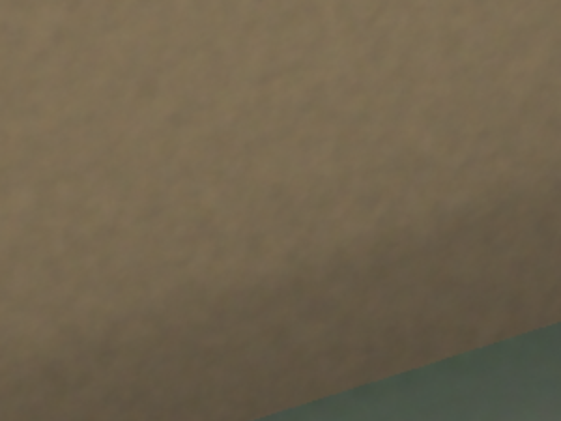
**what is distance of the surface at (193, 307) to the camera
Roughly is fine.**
44 centimetres

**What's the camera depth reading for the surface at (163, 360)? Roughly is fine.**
44 centimetres

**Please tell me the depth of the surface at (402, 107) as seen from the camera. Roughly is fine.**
43 centimetres

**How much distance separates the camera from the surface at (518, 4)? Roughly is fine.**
43 centimetres

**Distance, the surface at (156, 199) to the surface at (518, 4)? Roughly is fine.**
5 centimetres

